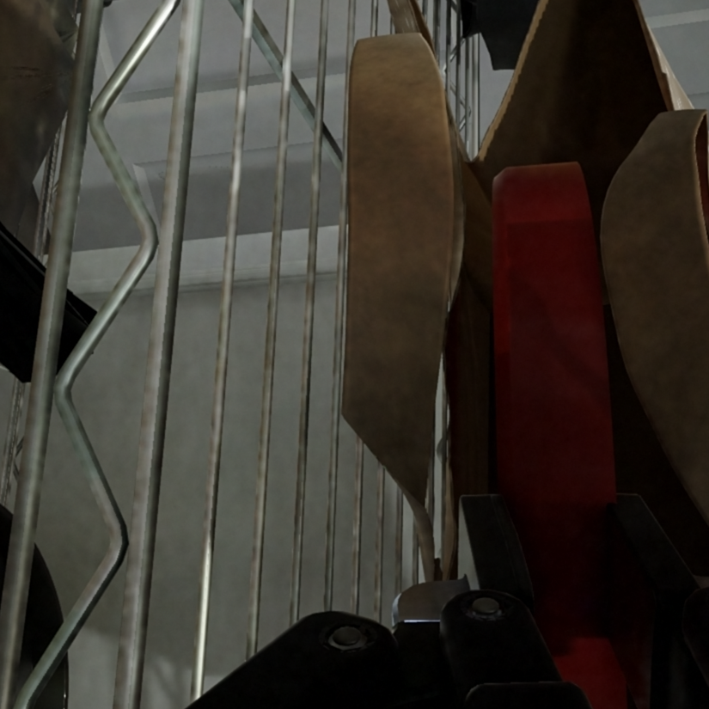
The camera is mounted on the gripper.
depth of the spot at pixel (662, 298) (cm): 15
real distance the spot at pixel (161, 351) to the spot at pixel (409, 238) (cm): 6
depth separation the spot at pixel (504, 345) to the spot at pixel (304, 598) (cm): 63
the spot at pixel (161, 351) or the spot at pixel (409, 238) in front: spot at pixel (409, 238)
point-to-point distance the spot at pixel (662, 298)–the spot at pixel (392, 376) (cm): 5
the spot at pixel (392, 376) camera depth (cm): 18
the spot at pixel (344, 413) distance to camera (cm): 18
